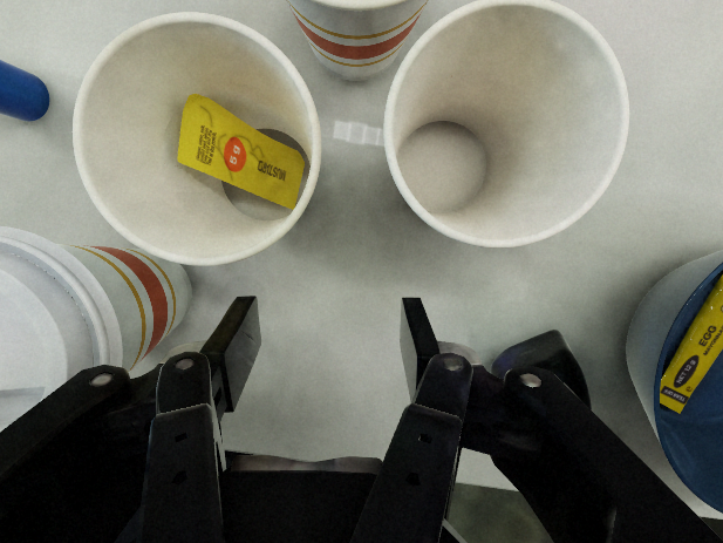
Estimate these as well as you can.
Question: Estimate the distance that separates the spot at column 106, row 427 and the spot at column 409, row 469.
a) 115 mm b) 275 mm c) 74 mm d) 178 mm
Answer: c) 74 mm

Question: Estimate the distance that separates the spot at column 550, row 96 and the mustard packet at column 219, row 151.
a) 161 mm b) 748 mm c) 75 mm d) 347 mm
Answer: a) 161 mm

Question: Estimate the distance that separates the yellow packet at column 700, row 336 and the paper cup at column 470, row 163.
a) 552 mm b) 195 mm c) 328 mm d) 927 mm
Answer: b) 195 mm

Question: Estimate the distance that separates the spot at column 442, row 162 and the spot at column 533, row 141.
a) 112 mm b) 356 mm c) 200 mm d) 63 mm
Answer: d) 63 mm

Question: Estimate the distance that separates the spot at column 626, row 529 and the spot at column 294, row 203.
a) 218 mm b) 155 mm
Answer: a) 218 mm

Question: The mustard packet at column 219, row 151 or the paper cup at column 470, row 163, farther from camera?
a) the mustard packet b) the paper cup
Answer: b) the paper cup

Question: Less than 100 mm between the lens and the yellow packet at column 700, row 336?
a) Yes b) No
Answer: b) No

